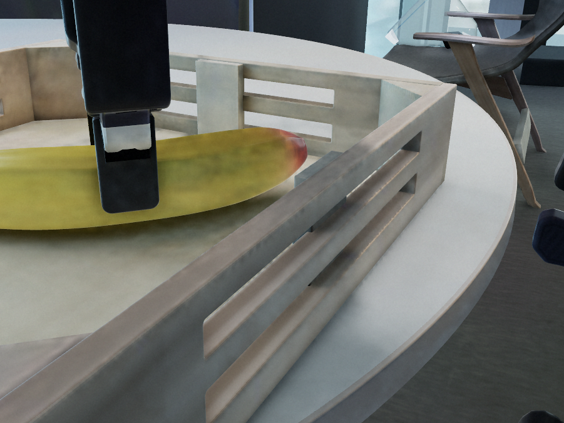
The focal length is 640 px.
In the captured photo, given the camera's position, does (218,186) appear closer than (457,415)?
Yes

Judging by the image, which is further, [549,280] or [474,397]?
[549,280]

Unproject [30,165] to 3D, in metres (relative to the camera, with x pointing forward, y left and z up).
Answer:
(0.255, 0.101, 0.019)

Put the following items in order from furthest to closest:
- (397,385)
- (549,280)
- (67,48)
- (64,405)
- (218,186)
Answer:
(549,280), (67,48), (218,186), (397,385), (64,405)

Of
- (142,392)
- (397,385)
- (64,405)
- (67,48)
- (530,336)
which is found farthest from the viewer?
(530,336)

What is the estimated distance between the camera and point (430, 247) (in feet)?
0.92

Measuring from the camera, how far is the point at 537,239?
0.36 meters

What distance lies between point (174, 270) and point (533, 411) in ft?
0.46

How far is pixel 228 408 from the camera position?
16.5 centimetres

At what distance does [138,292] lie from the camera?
23.2cm

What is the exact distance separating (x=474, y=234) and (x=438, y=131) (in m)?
0.06

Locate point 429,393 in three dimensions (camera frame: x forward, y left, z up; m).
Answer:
(1.345, -0.307, -0.381)

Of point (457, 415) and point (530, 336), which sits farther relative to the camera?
point (530, 336)

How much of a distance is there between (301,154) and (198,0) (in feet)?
6.43

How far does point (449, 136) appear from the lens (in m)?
0.34

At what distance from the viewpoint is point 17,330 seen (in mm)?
208

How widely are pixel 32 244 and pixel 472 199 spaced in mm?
214

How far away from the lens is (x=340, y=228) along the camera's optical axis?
215 mm

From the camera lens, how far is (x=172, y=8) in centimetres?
200.1

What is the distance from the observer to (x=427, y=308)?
0.770 feet

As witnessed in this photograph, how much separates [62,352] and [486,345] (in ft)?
4.96

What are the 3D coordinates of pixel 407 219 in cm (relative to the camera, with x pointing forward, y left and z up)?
(29.7, -5.8, -0.4)

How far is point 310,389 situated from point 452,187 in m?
0.19
